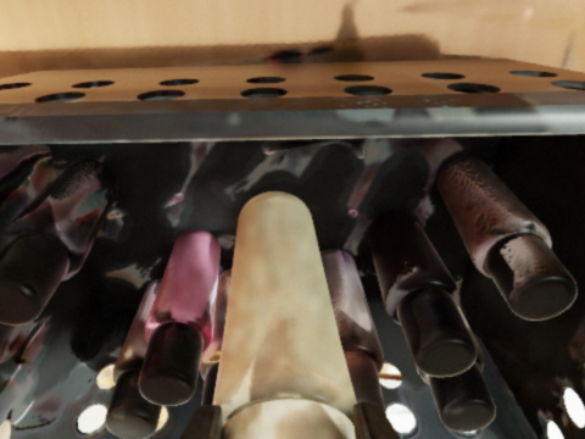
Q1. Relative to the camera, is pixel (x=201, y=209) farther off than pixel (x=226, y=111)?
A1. yes

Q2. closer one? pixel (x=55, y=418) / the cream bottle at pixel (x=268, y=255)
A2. It looks like the cream bottle at pixel (x=268, y=255) is nearer.

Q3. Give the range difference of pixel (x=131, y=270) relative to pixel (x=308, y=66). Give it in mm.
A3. It's 68 millimetres farther away.

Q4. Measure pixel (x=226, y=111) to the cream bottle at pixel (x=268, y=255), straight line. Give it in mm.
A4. Straight line: 39 millimetres.

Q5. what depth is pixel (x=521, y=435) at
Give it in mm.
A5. Depth: 222 millimetres.

